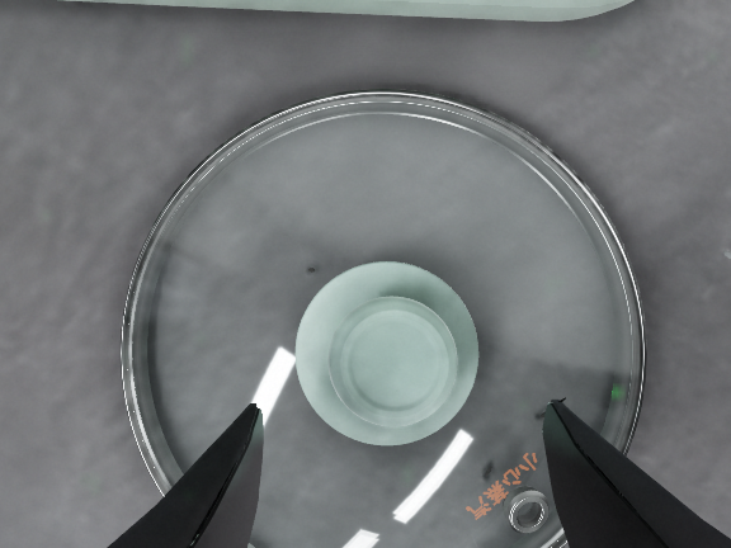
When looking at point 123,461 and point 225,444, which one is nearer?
point 225,444

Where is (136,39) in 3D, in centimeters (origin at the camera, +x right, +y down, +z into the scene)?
(-7.3, -7.5, 19.0)

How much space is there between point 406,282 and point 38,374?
4.68 inches

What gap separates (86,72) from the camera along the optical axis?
0.621 ft

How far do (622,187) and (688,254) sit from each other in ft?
0.097

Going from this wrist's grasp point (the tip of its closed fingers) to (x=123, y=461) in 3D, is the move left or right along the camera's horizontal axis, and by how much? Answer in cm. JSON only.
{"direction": "left", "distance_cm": 8.3}

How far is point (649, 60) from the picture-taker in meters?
0.195

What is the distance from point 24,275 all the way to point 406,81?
0.443ft

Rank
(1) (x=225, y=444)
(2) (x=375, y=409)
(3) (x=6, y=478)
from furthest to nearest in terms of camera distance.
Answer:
(3) (x=6, y=478) → (2) (x=375, y=409) → (1) (x=225, y=444)

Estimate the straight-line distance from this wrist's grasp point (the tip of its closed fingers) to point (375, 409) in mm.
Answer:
7

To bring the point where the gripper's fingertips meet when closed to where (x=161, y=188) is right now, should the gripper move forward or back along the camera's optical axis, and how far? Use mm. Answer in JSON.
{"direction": "forward", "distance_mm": 55}

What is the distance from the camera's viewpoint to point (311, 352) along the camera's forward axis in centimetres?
16.1

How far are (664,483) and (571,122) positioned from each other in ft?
0.383

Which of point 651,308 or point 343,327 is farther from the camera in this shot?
point 651,308

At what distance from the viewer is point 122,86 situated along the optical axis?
0.621 feet

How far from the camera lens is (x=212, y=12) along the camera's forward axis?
0.191 metres

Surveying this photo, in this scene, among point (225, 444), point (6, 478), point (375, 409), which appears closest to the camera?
point (225, 444)

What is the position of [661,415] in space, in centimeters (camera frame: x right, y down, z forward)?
(9.2, 4.4, 19.1)

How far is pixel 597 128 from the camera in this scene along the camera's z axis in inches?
7.62

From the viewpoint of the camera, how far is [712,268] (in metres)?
0.193

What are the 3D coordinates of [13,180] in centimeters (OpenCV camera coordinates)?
(-11.1, -2.9, 18.7)

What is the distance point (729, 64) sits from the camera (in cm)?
19.6

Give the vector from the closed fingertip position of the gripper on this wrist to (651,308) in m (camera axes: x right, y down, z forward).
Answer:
(0.082, -0.023, 0.058)

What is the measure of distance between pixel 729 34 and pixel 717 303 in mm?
86

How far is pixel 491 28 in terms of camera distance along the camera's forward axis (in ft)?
0.635

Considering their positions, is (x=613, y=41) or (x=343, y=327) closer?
(x=343, y=327)

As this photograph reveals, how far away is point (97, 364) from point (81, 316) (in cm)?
1.6
